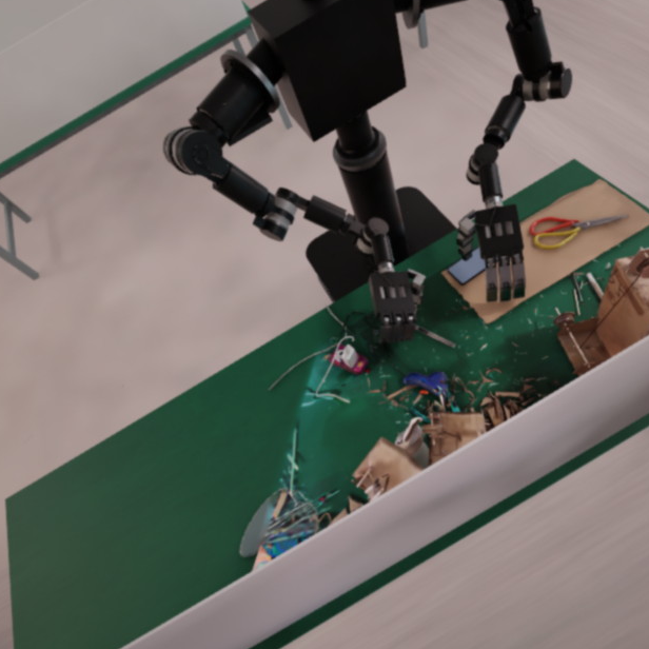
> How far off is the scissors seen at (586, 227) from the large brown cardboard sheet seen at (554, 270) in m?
Approximately 0.16 m
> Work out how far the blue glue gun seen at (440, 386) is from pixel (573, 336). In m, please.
Approximately 0.36 m
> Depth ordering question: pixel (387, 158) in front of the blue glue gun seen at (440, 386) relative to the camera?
No
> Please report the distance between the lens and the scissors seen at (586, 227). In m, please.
Approximately 1.31 m
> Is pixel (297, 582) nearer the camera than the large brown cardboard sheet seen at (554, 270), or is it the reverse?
Pixel (297, 582)
